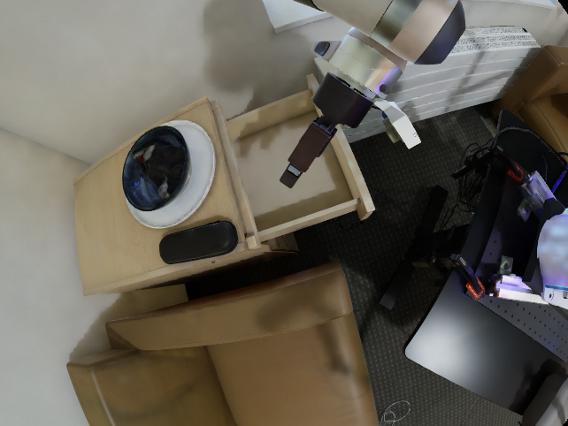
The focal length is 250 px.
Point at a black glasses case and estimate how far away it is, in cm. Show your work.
Pixel: (188, 248)
Edge pixels: (193, 227), (202, 258)
Size in the image = √((202 - 193)² + (258 - 227)²) = 32 px
Actual size ≈ 6.4 cm
Depth = focal length · actual size / size in the image = 250 · 6.4 / 32 = 50.0 cm
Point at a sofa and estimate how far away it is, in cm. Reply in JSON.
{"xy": [168, 390], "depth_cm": 55.0}
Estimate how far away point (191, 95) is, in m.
0.680
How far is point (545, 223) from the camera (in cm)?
24.3
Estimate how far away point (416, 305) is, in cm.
98.5
